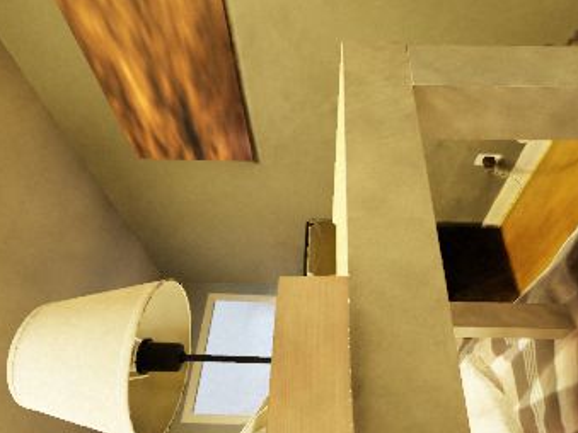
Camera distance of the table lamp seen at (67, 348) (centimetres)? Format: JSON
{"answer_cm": 49.1}
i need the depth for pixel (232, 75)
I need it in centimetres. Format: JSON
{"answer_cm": 172.2}
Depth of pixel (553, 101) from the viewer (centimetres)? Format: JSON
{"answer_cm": 27.2}
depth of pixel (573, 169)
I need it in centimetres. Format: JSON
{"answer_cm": 161.5}
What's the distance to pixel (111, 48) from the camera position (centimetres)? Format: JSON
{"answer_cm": 168.5}
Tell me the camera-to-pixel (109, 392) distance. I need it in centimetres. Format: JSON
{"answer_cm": 46.2}
